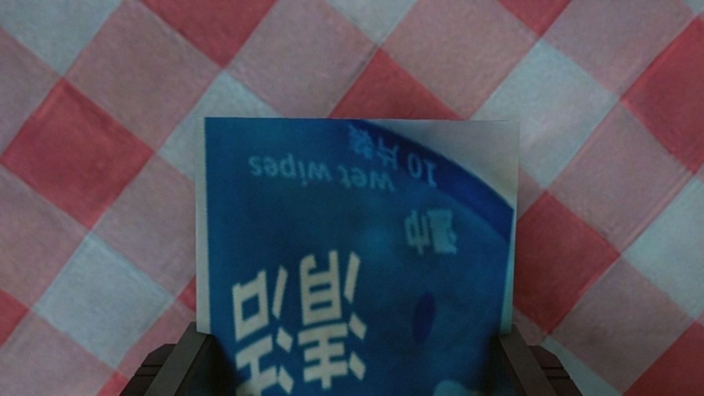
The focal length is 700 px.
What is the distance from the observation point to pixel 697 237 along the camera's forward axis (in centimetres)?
19.9

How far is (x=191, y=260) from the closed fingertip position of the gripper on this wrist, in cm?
6.9

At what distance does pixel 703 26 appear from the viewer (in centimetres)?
18.7

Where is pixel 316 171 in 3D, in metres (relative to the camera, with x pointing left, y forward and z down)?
(0.007, 0.134, -0.005)

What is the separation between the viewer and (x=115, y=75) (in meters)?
0.188

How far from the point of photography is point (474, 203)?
13.6cm

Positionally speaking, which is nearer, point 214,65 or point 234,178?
point 234,178

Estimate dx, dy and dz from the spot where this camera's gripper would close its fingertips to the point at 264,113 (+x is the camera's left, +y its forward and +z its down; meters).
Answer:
(0.024, 0.039, -0.060)

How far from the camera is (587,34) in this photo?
187 millimetres

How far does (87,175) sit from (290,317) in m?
0.089

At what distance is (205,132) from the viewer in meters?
0.135

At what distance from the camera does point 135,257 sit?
7.83 inches

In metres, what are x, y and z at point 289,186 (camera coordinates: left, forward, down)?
(0.012, 0.134, -0.002)

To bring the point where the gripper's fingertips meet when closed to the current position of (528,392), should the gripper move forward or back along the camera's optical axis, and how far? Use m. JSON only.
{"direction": "back", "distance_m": 0.034}

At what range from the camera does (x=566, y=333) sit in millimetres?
205

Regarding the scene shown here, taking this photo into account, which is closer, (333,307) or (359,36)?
(333,307)

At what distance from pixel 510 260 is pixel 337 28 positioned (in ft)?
0.268

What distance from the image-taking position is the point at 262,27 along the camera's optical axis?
186 millimetres

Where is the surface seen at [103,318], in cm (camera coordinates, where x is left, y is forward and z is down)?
(7.2, 20.3, 3.5)

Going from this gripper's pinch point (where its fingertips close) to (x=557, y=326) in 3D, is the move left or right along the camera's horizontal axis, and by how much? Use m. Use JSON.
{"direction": "right", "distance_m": 0.060}

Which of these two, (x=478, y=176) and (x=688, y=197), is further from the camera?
(x=688, y=197)

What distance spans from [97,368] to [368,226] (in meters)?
0.115

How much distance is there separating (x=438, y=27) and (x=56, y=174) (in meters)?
0.111

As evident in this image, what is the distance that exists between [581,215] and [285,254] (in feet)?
0.327

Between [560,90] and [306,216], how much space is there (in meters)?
0.092
